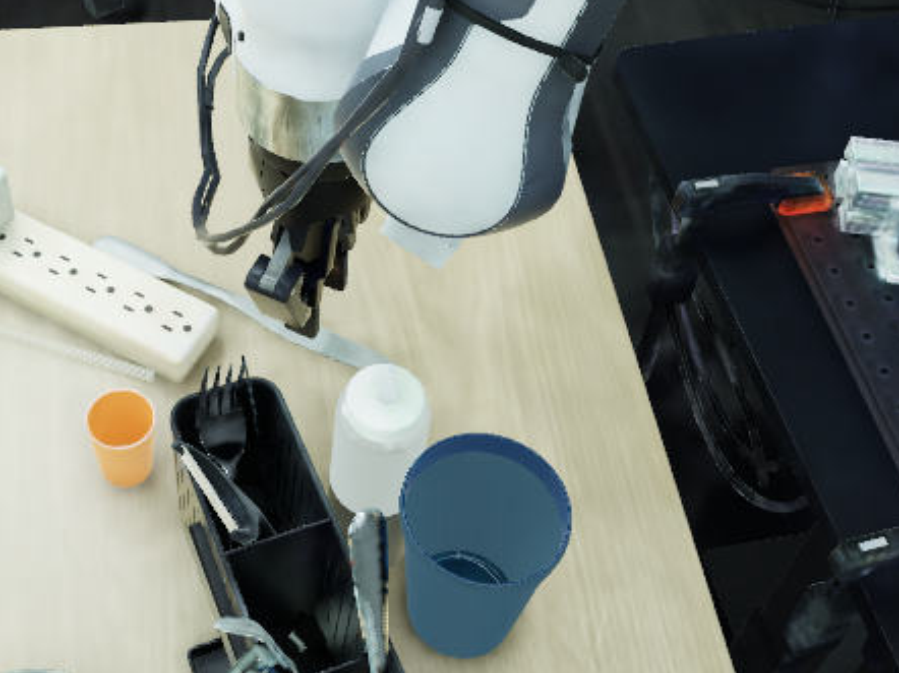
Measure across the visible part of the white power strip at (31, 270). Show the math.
Actual span ≈ 5.2 cm
Opposite edges: (16, 300), (52, 230)
Span in the image = √((52 - 16)² + (300 - 230)²) = 79 px
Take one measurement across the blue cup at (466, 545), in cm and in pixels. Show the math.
Actual span ≈ 7.9 cm
Opposite edges: (404, 545), (566, 545)
Span in the image = 566 - 404 = 162 px
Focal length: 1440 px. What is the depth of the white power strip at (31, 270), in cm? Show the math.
Distance from the camera = focal length × actual span / span in the image = 1440 × 5.2 / 79 = 94.8 cm
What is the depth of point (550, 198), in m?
0.60
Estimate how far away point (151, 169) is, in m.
1.02
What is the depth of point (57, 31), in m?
1.11
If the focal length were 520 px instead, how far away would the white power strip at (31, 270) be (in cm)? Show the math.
Distance from the camera = focal length × actual span / span in the image = 520 × 5.2 / 79 = 34.2 cm
